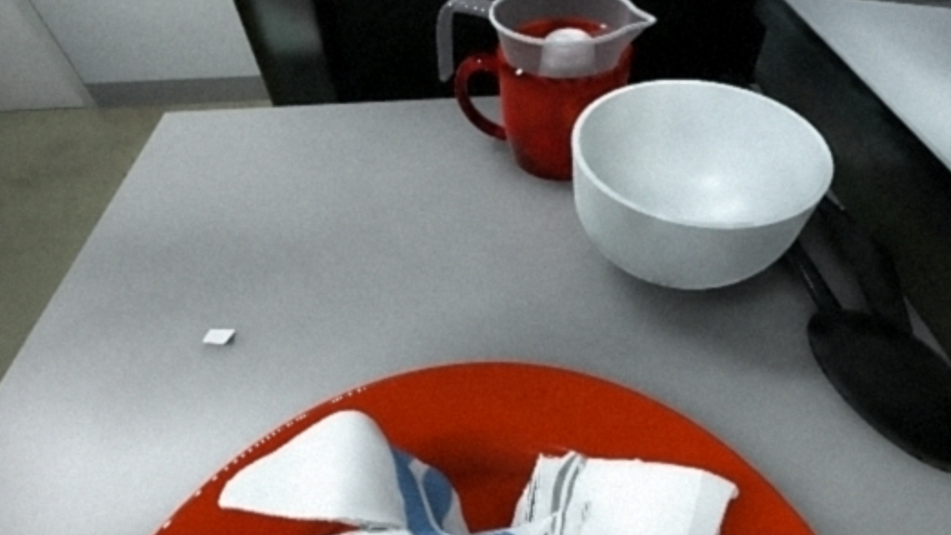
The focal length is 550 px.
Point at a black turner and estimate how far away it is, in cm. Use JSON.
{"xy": [864, 255], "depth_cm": 30.2}
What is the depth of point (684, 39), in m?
0.490
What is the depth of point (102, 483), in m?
0.243
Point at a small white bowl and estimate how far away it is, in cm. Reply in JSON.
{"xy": [700, 206], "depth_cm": 34.4}
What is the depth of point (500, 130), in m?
0.383
